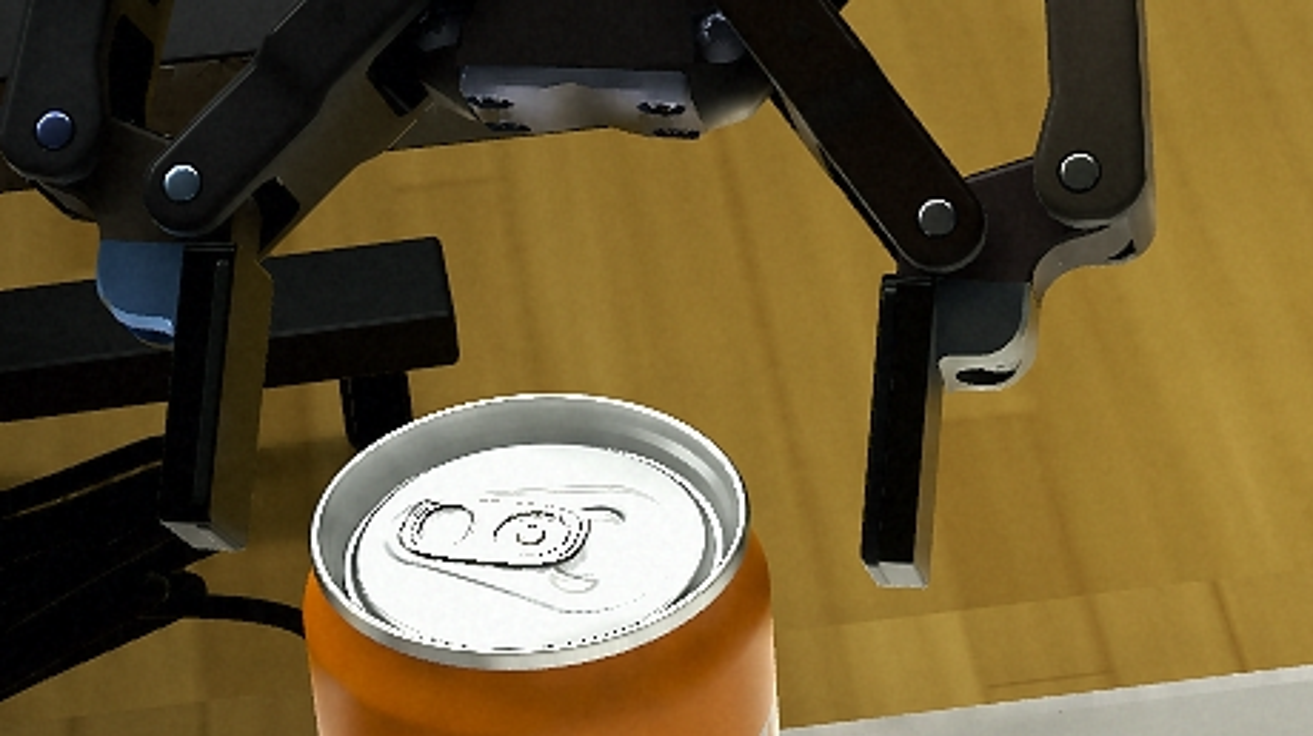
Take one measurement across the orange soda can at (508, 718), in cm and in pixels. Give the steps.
Real span ≈ 5.7 cm
Edges: (319, 730), (776, 703)
Span in the image = sqrt((776 - 319)^2 + (730 - 703)^2) = 458 px
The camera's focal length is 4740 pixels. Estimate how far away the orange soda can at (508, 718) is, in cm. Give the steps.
Distance = focal length * real span / span in the image = 4740 * 5.7 / 458 = 59.0 cm
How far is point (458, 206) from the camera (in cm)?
242.6
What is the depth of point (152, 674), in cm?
212.1
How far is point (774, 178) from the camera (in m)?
2.44
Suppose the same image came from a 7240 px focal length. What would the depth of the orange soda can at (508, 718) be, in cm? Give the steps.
Distance = focal length * real span / span in the image = 7240 * 5.7 / 458 = 90.1 cm
